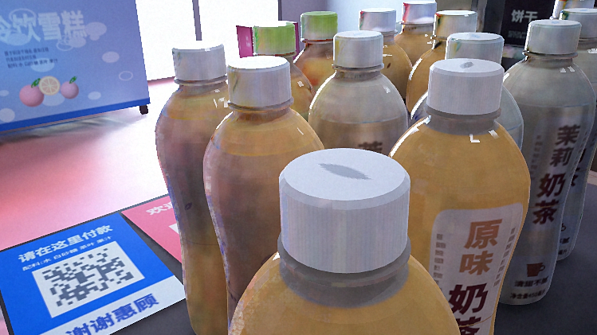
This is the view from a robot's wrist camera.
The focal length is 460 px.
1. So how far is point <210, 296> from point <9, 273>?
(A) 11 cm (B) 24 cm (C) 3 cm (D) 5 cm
B
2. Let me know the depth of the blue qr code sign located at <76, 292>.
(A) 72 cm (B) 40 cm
B
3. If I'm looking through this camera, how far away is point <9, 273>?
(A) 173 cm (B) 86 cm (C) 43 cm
C
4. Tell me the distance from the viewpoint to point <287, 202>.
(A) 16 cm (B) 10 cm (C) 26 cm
B
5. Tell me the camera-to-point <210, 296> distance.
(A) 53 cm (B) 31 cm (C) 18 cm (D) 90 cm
B
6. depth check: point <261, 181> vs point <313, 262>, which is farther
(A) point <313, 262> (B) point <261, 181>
B
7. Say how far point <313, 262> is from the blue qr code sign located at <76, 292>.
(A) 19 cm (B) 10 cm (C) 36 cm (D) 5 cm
C
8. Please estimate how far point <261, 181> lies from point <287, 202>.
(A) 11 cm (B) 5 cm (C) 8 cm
A
